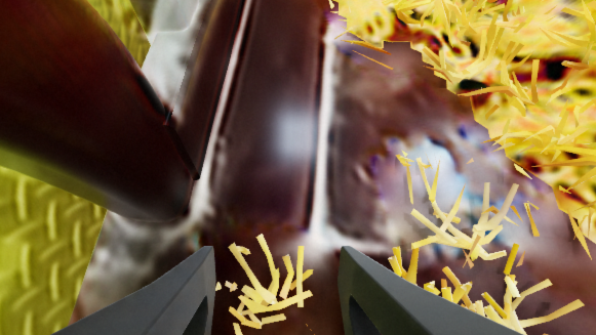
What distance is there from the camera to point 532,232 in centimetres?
12.5

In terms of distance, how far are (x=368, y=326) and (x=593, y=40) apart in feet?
0.389

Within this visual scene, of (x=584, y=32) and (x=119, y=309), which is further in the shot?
(x=584, y=32)

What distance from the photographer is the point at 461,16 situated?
0.163 meters

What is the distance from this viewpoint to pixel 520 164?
0.454ft

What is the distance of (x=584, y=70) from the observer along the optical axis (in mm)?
134

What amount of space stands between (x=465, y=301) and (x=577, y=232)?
47 mm

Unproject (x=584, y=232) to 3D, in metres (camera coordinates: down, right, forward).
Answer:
(0.020, 0.089, 0.125)

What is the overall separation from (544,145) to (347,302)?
0.089 meters

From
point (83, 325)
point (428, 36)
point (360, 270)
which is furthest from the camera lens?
point (428, 36)

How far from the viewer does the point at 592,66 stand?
13.3cm

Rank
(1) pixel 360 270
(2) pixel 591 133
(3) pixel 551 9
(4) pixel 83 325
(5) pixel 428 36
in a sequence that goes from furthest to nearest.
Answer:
(5) pixel 428 36 > (3) pixel 551 9 > (2) pixel 591 133 > (1) pixel 360 270 > (4) pixel 83 325

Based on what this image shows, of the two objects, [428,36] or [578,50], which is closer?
[578,50]

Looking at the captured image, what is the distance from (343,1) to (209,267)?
148mm

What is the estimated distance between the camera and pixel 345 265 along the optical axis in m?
0.103

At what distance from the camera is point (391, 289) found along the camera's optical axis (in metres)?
0.073

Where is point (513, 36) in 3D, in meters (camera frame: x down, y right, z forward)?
(-0.051, 0.083, 0.154)

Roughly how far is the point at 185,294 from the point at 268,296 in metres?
0.042

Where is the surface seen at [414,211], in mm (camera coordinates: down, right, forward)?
(14, 37, 124)

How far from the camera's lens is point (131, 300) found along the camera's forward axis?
0.063m

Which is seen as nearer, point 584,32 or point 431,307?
point 431,307

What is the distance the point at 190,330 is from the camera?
0.299 ft

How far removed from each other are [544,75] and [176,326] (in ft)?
0.487
